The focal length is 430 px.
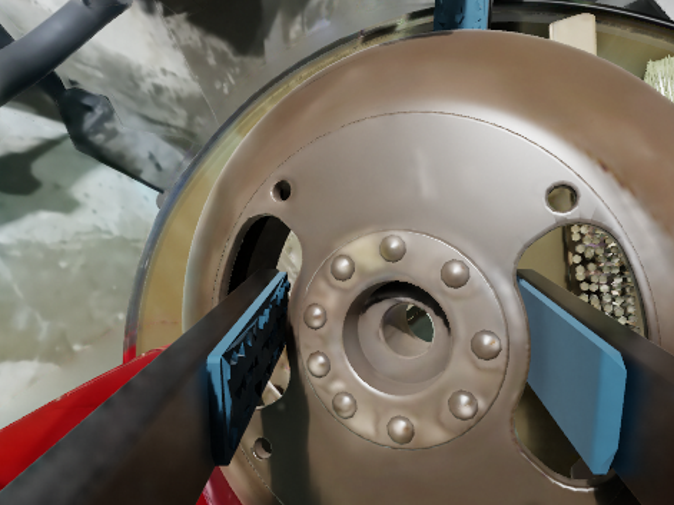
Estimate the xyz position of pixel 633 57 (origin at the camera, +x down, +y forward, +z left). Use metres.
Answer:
(-0.117, 0.245, -0.179)

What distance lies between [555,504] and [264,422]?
67mm

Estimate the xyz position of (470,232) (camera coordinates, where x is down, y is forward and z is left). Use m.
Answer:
(-0.004, 0.089, -0.028)

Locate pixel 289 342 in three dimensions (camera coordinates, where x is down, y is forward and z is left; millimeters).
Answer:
(22, 107, 11)

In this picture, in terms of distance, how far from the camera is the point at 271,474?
0.109 meters

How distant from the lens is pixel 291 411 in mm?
107

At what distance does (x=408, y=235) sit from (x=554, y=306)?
0.033m

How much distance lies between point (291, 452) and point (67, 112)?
581mm

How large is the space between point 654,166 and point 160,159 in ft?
2.152

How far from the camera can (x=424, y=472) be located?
0.093 meters

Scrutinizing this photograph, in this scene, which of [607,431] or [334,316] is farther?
[334,316]

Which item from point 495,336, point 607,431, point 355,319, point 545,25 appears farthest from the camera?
point 545,25

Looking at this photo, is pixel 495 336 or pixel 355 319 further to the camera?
pixel 355 319

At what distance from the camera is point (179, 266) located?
1.304ft

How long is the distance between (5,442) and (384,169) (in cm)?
35.3

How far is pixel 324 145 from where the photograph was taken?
104mm

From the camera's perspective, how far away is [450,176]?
3.60 inches

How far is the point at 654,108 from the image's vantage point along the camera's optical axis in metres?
0.087

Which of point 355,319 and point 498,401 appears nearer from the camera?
point 498,401

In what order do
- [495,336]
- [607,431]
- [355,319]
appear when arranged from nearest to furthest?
1. [607,431]
2. [495,336]
3. [355,319]

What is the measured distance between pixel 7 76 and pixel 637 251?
1.756 ft

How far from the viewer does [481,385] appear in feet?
0.286

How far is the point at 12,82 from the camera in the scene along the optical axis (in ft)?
1.427
